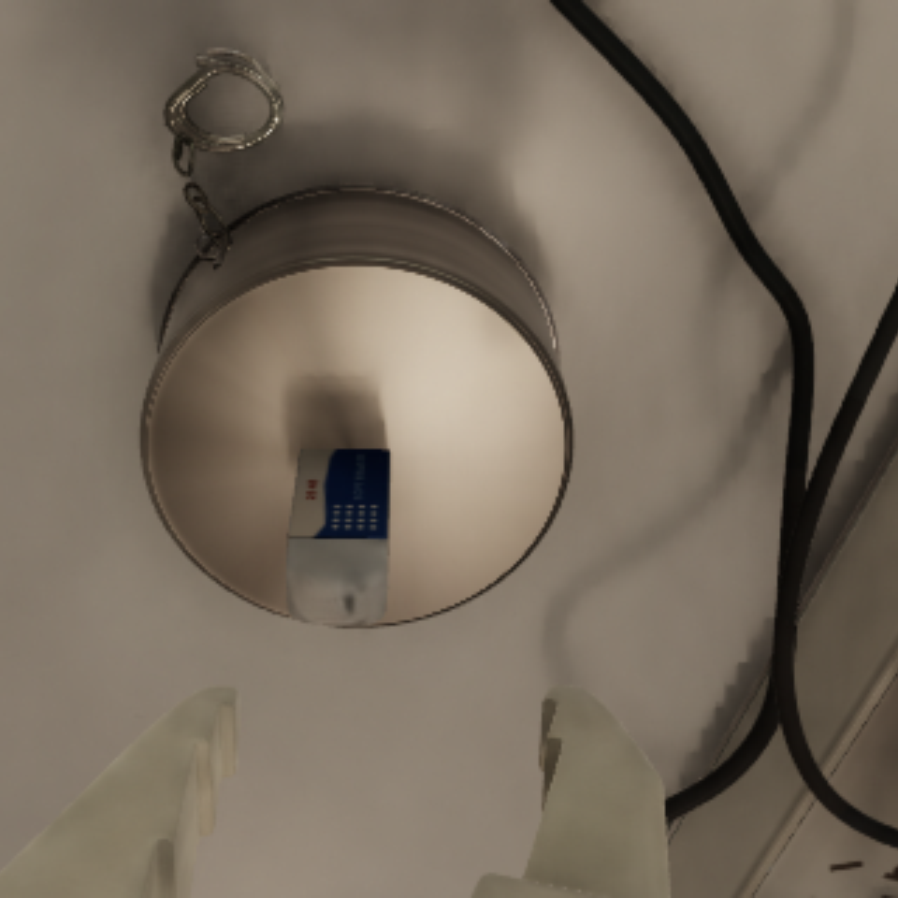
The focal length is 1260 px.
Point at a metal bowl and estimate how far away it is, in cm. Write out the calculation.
Location: (369, 315)
Endpoints: (143, 405), (569, 405)
Size in pixels = 569 - 143 = 426 px
Real size ≈ 7.3 cm
Distance = focal length · real size / size in pixels = 1260 · 7.3 / 426 = 21.6 cm
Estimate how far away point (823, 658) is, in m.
0.260
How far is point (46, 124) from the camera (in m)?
0.228
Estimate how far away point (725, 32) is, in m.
0.216
